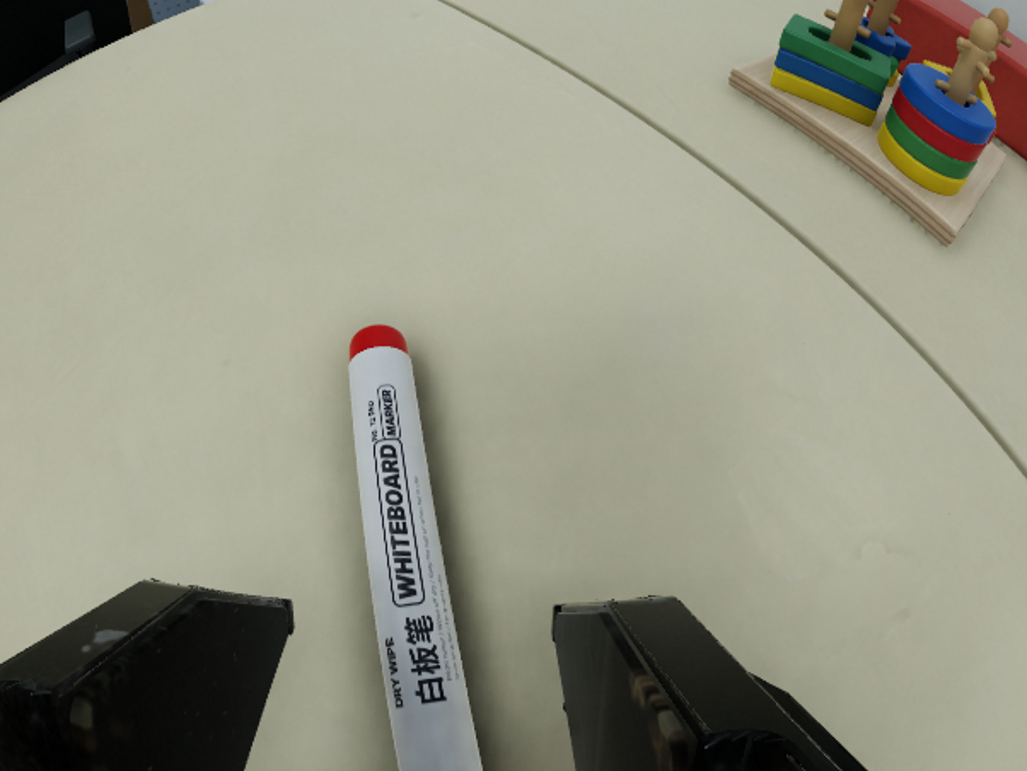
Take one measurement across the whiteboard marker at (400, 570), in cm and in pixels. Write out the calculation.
Actual size ≈ 1.4 cm
Endpoints: (370, 576), (443, 563)
Apparent size = √((443 - 370)² + (576 - 563)²) = 74 px
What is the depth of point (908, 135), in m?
0.168
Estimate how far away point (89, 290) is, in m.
0.158
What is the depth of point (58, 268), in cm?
16.5
